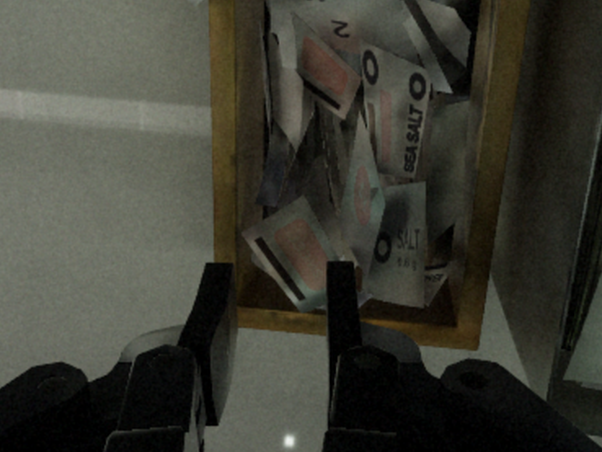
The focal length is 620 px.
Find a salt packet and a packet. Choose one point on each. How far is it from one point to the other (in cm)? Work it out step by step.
Salt packet: at (392, 139), depth ≈ 19.3 cm
Packet: at (284, 232), depth ≈ 19.9 cm
Gap across the image ≈ 4.4 cm
Depth gap = 19.9 − 19.3 = 0.6 cm
Total distance = √(gap across the image² + depth gap²) = √(4.4² + 0.6²) = 4.4 cm
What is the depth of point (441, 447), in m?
0.115
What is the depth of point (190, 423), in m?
0.103
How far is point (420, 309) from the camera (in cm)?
21.4
